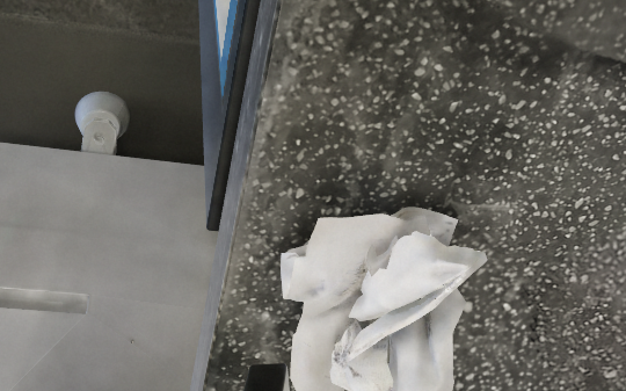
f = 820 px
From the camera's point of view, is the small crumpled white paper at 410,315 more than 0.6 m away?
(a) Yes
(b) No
(b)
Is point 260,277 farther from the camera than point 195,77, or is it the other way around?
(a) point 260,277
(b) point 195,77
(b)
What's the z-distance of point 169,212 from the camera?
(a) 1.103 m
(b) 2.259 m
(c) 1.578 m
(a)
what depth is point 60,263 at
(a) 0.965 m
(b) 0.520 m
(a)
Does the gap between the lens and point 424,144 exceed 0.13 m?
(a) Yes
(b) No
(a)
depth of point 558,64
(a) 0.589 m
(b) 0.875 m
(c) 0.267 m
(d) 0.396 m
(c)
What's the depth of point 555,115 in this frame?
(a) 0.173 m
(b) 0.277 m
(b)
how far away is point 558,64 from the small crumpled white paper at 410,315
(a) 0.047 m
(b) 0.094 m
(b)
